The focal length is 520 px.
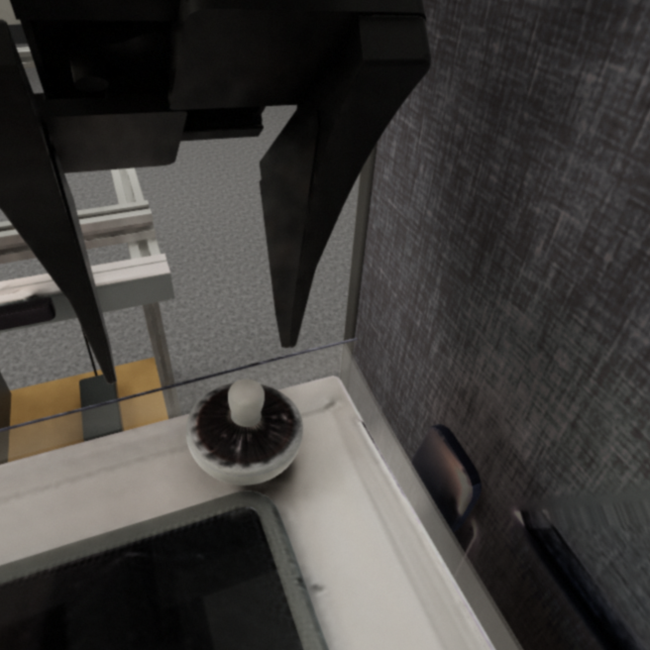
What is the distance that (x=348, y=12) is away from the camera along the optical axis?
0.122 metres

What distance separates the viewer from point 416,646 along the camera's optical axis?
0.547 ft

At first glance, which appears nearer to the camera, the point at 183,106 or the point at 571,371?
the point at 183,106

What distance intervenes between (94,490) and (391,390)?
238 mm

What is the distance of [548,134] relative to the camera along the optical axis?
203 millimetres

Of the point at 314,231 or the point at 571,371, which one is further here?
the point at 571,371

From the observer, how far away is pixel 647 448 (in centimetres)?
19.5

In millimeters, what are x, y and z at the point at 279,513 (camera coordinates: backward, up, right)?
(-195, -70, -17)

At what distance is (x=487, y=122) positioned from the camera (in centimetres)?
23.2

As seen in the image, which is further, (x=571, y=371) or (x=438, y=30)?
(x=438, y=30)

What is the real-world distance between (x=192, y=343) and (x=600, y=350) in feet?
3.461

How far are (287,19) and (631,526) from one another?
8.50 inches

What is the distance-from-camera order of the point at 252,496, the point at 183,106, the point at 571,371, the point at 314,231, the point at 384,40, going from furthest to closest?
the point at 571,371
the point at 252,496
the point at 314,231
the point at 183,106
the point at 384,40

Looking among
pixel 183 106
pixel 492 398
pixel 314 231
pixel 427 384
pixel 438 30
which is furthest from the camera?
pixel 427 384

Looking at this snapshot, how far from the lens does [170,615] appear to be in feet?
0.541

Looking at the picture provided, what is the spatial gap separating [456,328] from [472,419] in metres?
0.053

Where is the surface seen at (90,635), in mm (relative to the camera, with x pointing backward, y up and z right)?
(-159, -95, -72)

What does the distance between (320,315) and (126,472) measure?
3.512 ft

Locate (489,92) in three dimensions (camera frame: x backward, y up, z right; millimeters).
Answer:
(-227, 100, 71)

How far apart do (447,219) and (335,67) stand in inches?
6.00

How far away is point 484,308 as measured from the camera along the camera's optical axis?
266 millimetres

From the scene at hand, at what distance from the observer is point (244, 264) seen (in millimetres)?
1418

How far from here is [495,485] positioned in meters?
0.292
